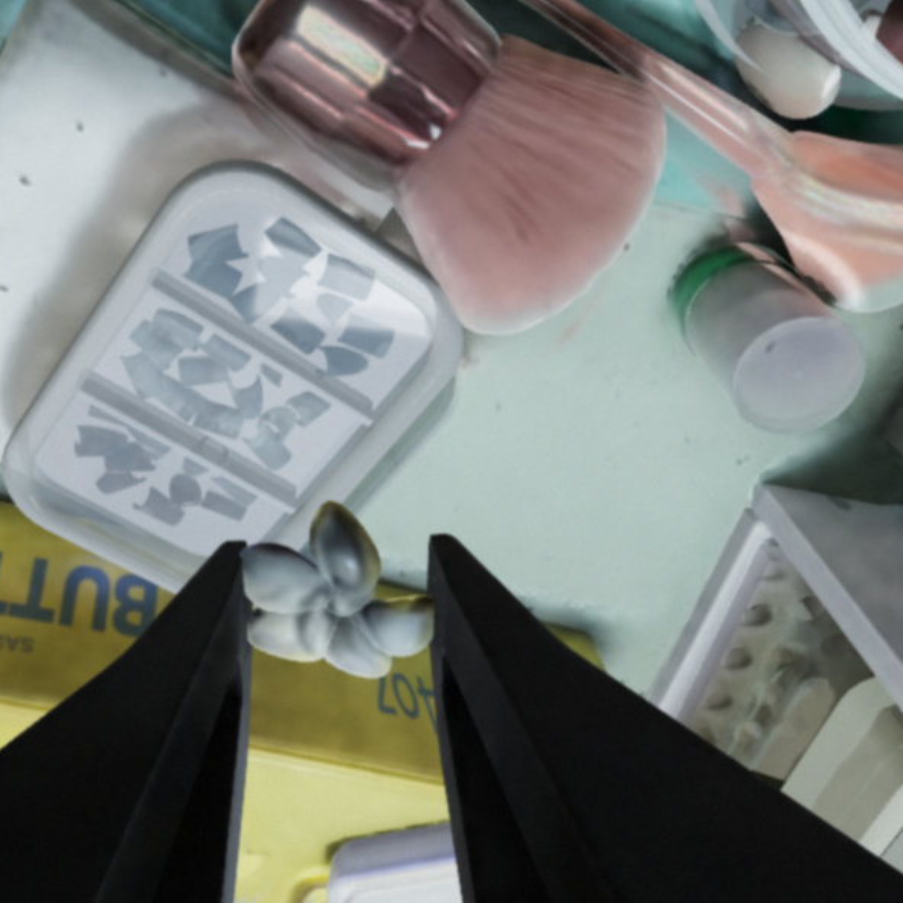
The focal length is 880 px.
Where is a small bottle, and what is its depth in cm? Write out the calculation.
Position in the image: (780, 353)
Endpoints: (707, 283), (838, 415)
Span in pixels = √((838 − 707)² + (415 − 283)²) = 186 px
Physical span ≈ 3.7 cm
Distance from the camera = focal length × physical span / span in pixels = 880 × 3.7 / 186 = 17.5 cm
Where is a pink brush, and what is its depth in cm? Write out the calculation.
Position in the image: (476, 130)
Endpoints: (245, 21), (623, 247)
Span in pixels = √((623 − 245)² + (247 − 21)²) = 440 px
Physical span ≈ 7.5 cm
Distance from the camera = focal length × physical span / span in pixels = 880 × 7.5 / 440 = 15.0 cm
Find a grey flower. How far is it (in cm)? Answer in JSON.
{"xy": [290, 604], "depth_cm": 10.7}
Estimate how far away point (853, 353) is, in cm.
17.5
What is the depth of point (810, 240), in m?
0.182
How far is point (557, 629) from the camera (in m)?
0.253
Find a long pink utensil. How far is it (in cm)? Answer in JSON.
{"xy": [819, 188], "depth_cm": 17.6}
